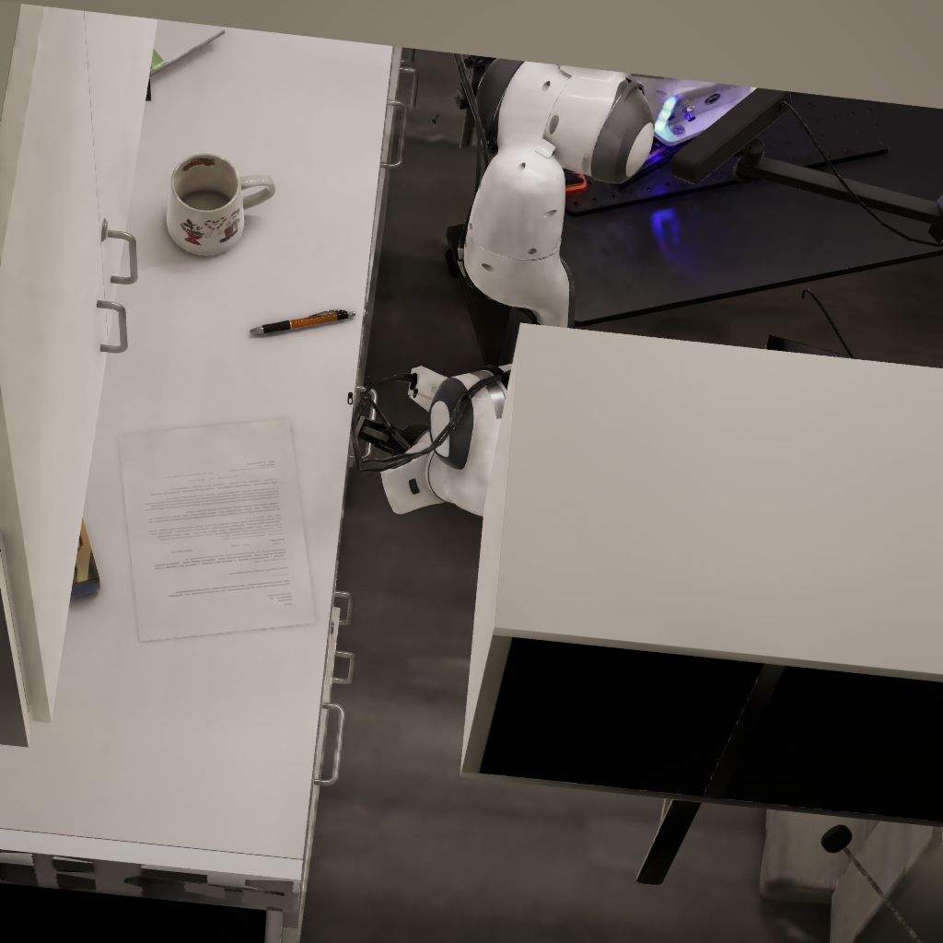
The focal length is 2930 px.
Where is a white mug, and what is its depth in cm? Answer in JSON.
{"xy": [213, 229], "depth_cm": 375.3}
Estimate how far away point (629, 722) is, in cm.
281.1
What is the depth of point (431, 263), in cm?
480.6
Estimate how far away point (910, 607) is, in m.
2.653
